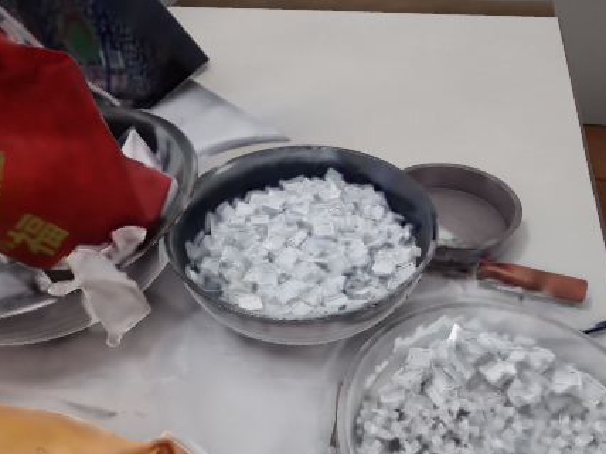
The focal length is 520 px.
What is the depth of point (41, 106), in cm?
41.5
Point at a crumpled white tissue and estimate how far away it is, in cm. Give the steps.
Pixel: (98, 273)
Endpoints: (66, 265), (134, 324)
Span in the image = sqrt((134 - 66)^2 + (324 - 265)^2) = 90 px
Actual span ≈ 7.5 cm
Depth = focal length * actual span / span in the image = 520 * 7.5 / 90 = 43.3 cm
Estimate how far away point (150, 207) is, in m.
0.478
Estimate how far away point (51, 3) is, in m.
0.752
